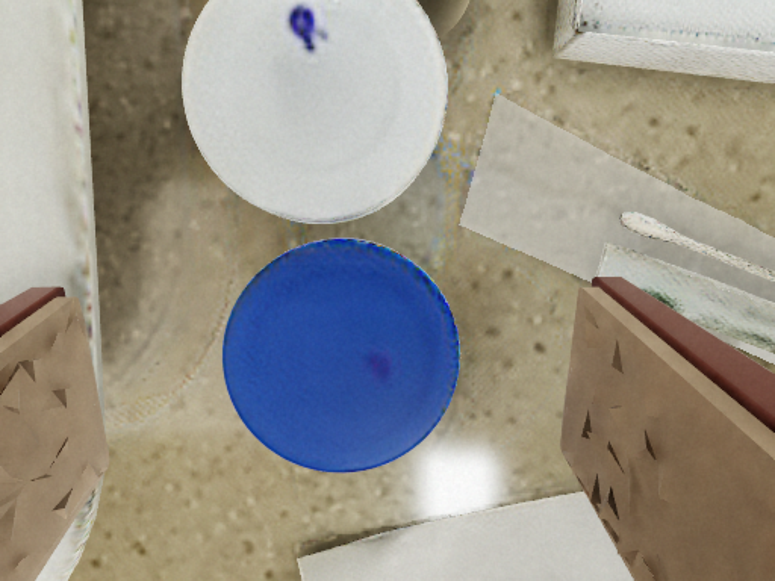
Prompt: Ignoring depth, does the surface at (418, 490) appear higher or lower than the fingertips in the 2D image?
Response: Lower.

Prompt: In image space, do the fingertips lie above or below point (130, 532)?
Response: Above.

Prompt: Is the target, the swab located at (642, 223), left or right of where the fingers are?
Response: Right.

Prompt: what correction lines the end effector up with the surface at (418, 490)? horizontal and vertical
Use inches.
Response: 0.7 in right, then 2.7 in down.

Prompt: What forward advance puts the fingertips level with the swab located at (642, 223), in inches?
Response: 3.1 in.

